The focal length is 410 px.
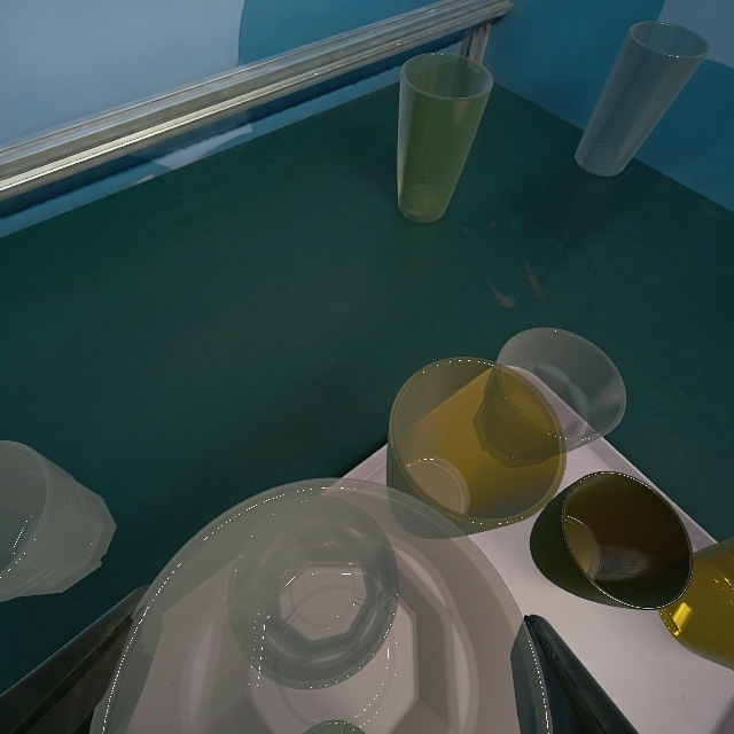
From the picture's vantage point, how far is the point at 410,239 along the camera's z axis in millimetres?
457

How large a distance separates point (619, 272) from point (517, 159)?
0.695 ft

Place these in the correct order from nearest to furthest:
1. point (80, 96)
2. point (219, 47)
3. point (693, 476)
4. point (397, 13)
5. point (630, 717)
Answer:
point (630, 717) → point (693, 476) → point (80, 96) → point (219, 47) → point (397, 13)

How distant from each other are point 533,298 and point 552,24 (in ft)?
1.61

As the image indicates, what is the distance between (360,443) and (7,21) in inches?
17.61

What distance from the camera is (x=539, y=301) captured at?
1.378ft

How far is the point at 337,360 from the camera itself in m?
0.37

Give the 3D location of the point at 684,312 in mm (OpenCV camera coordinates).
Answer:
(329, -57, 422)

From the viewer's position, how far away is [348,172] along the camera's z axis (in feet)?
1.68

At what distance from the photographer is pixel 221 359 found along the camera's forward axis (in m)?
0.37

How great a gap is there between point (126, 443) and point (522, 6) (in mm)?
809

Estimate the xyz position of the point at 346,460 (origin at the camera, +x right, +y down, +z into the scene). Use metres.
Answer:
(-0.016, 0.075, 0.326)

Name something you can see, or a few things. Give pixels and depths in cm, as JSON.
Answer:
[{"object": "tall amber glass", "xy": [460, 413], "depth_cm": 25.6}, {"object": "tall pale blue glass", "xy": [641, 103], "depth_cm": 45.0}, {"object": "tall green glass", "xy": [454, 88], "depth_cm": 40.3}, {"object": "brown glass", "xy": [615, 547], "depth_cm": 27.9}]

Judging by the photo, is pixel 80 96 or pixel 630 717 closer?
pixel 630 717

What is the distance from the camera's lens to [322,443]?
0.33m

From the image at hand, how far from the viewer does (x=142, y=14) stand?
38.3cm

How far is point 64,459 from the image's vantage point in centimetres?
31.6

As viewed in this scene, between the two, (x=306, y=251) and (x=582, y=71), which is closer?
(x=306, y=251)
